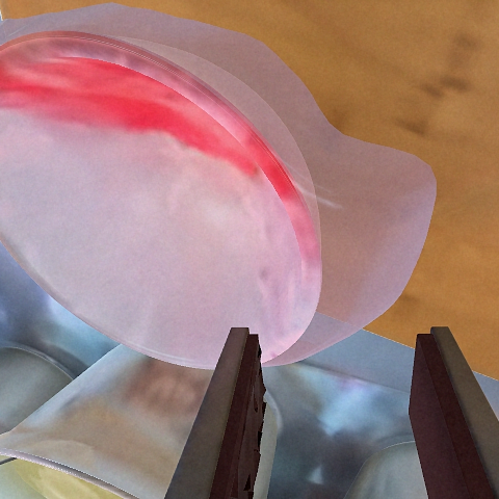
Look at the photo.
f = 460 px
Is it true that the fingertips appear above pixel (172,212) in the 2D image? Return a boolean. False.
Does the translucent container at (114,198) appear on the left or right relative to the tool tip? Left!
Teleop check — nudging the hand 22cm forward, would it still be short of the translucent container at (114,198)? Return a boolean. False
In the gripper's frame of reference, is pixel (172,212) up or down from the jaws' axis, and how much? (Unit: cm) The gripper's vertical error to pixel (172,212), expressed in its own frame, is 1.2cm down.
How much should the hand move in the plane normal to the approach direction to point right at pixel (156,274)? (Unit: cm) It's 7.9cm left and 3.7cm down in the gripper's frame.
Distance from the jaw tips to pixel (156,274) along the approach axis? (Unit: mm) 111mm ahead.
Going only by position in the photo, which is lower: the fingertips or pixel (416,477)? In the photo, pixel (416,477) appears lower than the fingertips.
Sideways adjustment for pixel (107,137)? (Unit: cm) That's 9.1cm left.
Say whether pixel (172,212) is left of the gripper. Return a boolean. True
